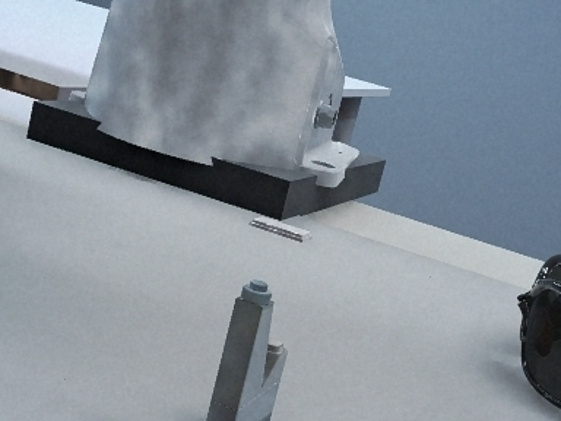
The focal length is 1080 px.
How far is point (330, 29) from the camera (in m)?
0.674
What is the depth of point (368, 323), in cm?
45.6
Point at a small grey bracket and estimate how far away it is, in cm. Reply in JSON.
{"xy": [243, 408], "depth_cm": 28.6}
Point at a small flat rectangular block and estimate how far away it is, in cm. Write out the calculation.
Location: (291, 233)
Endpoints: (252, 219), (312, 239)
Size in the image = √((312 − 252)² + (239 − 219)²) = 63 px
Actual size ≈ 3.4 cm
Depth = focal length × actual size / size in the image = 1080 × 3.4 / 63 = 58.3 cm
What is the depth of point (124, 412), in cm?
30.7
